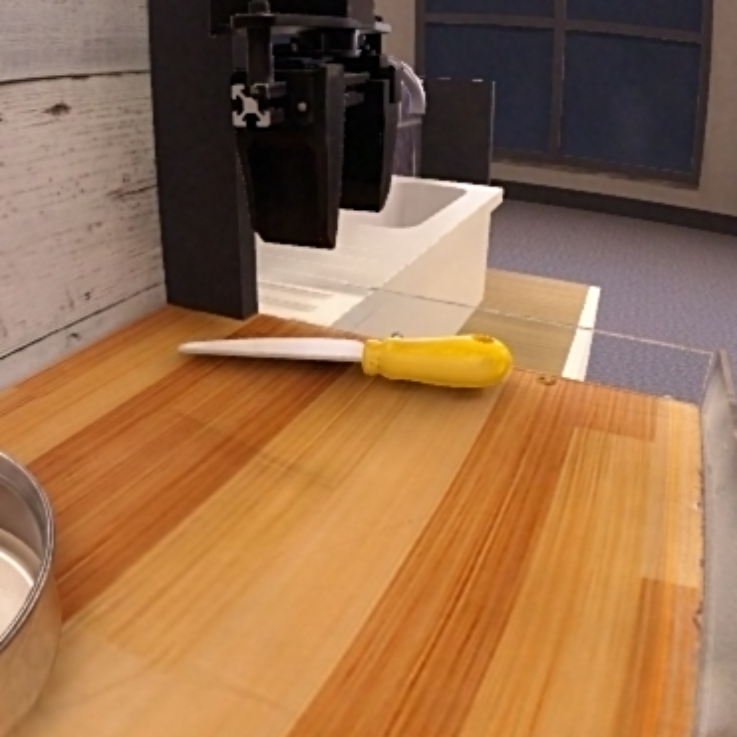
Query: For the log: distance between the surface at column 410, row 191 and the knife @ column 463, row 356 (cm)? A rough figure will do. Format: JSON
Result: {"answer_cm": 41}
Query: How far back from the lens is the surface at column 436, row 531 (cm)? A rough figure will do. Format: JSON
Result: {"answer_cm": 17}
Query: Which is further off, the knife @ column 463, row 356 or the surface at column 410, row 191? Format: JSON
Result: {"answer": "surface at column 410, row 191"}
